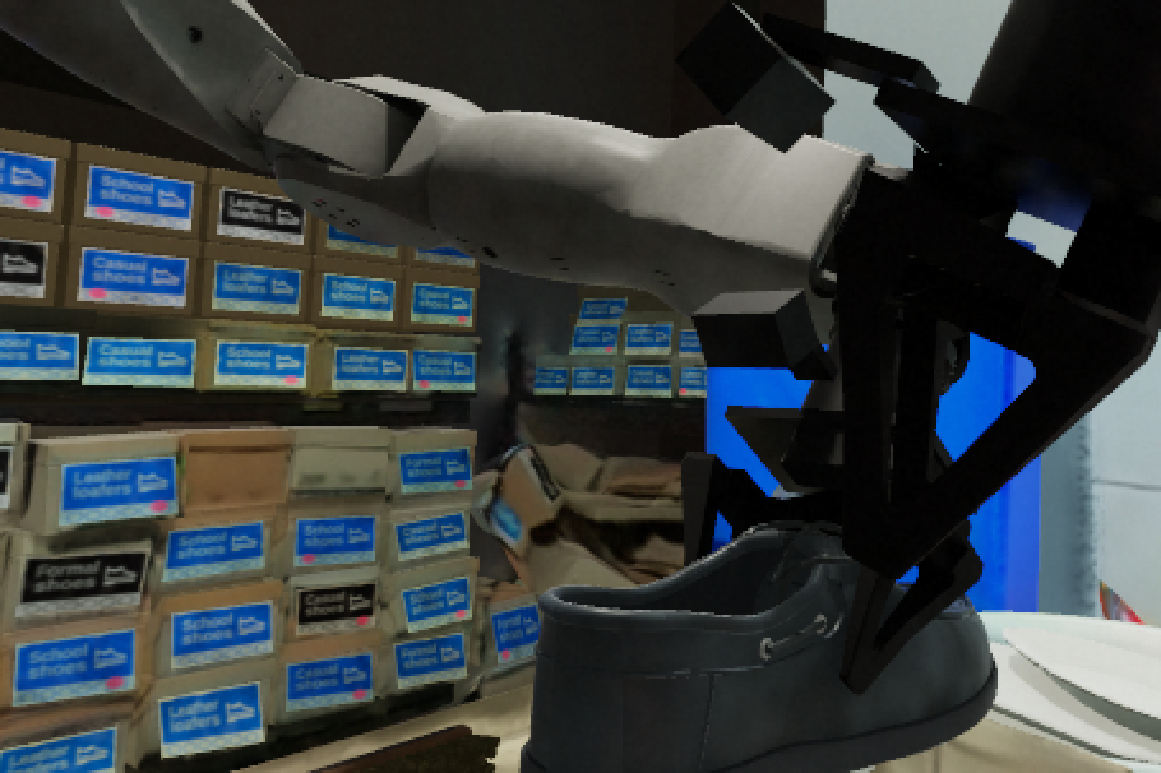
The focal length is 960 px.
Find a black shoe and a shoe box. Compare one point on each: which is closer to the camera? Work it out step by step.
Black shoe: pixel (634, 700), depth ≈ 29.1 cm
Shoe box: pixel (59, 488), depth ≈ 107.7 cm
Compare the depths: 29.1 < 107.7
Closer to the camera: black shoe
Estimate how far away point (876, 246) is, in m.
0.21
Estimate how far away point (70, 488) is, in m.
1.08
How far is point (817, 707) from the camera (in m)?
0.35
